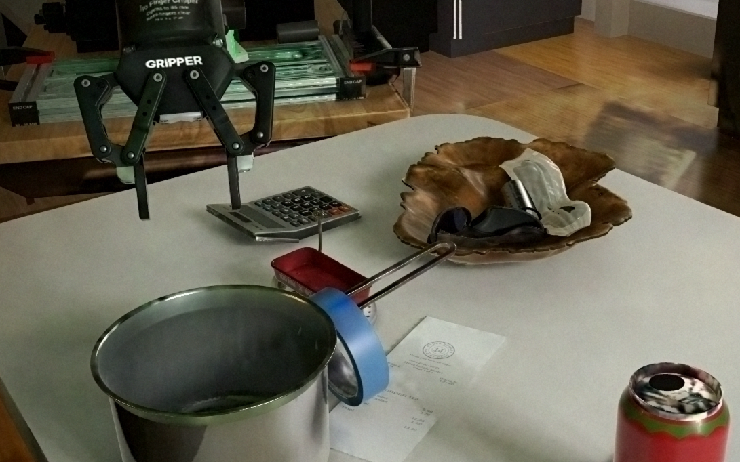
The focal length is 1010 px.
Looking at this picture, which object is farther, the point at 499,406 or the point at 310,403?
the point at 499,406

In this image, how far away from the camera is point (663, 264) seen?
101.8 cm

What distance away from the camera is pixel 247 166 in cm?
71.6

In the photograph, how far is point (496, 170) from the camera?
46.64 inches

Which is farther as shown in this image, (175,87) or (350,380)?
(350,380)

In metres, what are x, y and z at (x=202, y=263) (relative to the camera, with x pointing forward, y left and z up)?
(1.058, 0.176, -0.035)

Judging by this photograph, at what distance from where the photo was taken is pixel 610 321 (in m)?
0.923

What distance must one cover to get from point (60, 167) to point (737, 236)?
0.890 metres

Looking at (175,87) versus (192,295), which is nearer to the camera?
(175,87)

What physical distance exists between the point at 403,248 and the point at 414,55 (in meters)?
0.514

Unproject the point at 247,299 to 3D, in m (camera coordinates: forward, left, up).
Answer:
(0.787, 0.096, -0.054)

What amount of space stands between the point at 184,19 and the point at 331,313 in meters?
0.236

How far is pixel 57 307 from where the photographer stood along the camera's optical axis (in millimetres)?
984

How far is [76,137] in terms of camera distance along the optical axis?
1381 mm

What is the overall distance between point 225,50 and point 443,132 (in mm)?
702

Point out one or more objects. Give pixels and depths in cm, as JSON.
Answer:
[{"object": "red can", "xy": [692, 428], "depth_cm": 59.2}, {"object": "white paper slip", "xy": [421, 393], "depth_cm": 82.8}, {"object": "calculator", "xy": [296, 217], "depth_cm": 111.6}, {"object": "steel pot", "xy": [185, 365], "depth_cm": 79.9}, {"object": "blue ring", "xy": [376, 374], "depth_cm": 75.2}]

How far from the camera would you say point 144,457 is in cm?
67.8

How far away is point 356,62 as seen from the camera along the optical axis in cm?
149.9
